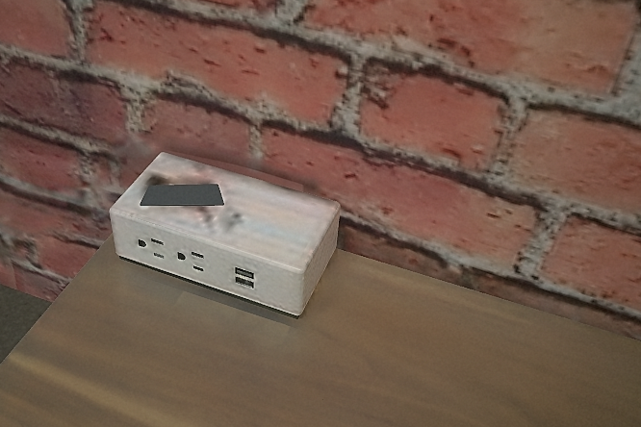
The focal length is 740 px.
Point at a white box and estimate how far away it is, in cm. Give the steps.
Pixel: (294, 229)
Edge pixels: (121, 195), (327, 263)
Span in pixels = √((327 − 121)² + (263 − 195)²) = 217 px
Real span ≈ 14.5 cm
Depth = focal length × real span / span in pixels = 740 × 14.5 / 217 = 49.4 cm
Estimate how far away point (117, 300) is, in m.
0.490
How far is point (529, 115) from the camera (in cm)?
41.7
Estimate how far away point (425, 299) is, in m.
0.494
